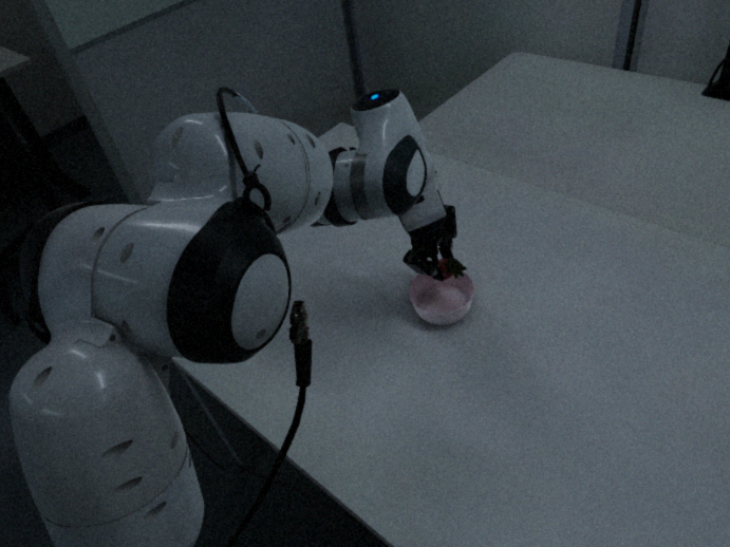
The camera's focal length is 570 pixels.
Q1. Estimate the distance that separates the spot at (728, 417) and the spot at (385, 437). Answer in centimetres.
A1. 50.0

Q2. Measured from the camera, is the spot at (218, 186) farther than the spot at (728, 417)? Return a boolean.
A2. false

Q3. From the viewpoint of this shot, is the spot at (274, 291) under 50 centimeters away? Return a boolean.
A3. true

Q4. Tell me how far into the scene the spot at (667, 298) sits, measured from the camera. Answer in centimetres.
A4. 98.5

